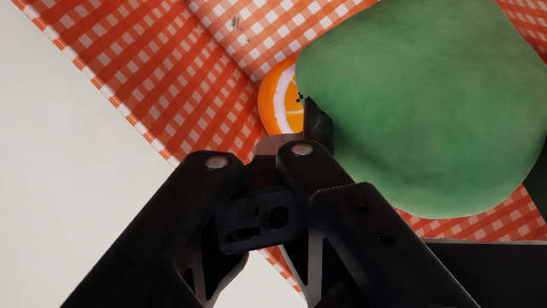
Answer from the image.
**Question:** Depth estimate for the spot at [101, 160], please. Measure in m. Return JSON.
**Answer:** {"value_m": 0.369}

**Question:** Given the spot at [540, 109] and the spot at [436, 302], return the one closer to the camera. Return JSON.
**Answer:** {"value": "spot at [436, 302]"}

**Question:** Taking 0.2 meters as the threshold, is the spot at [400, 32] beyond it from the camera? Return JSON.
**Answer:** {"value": false}

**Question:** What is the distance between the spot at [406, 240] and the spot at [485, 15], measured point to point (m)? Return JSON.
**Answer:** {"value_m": 0.078}

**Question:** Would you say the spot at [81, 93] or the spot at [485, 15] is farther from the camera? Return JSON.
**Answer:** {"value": "spot at [81, 93]"}

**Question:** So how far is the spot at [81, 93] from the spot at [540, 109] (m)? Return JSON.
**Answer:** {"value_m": 0.284}

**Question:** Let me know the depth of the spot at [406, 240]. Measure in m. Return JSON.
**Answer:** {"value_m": 0.087}

